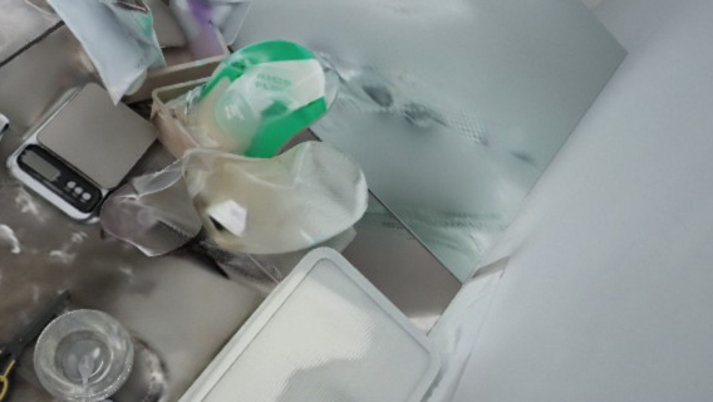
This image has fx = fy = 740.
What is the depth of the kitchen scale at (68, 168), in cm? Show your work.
Real size ≈ 20.2 cm
Edges: (40, 195), (124, 104)
Apparent size = √((124 − 40)² + (195 − 104)²) = 124 px
Depth = focal length × real size / apparent size = 740 × 20.2 / 124 = 120.5 cm
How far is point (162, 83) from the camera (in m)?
1.228
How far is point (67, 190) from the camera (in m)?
1.150
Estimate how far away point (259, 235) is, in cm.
113.0
